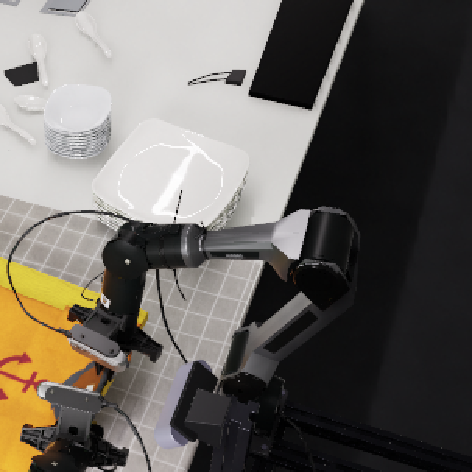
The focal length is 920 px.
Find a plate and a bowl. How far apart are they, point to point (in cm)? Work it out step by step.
Plate: pixel (136, 184), depth: about 164.6 cm
Bowl: pixel (91, 105), depth: about 176.3 cm
Difference in the image plane: about 18.8 cm
Depth difference = 176.3 - 164.6 = 11.7 cm
Total distance = sqrt(difference in the image plane^2 + depth difference^2) = sqrt(18.8^2 + 11.7^2) = 22.1 cm
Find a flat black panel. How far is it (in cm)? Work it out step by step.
Pixel: (302, 64)
Opposite edges: (268, 36), (330, 59)
Span in pixels = sqrt((330 - 268)^2 + (59 - 36)^2) = 66 px
Physical span: about 14.5 cm
Depth = focal length * physical span / span in pixels = 920 * 14.5 / 66 = 202.1 cm
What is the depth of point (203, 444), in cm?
224.1
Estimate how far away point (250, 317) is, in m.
2.470
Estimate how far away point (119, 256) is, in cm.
117.3
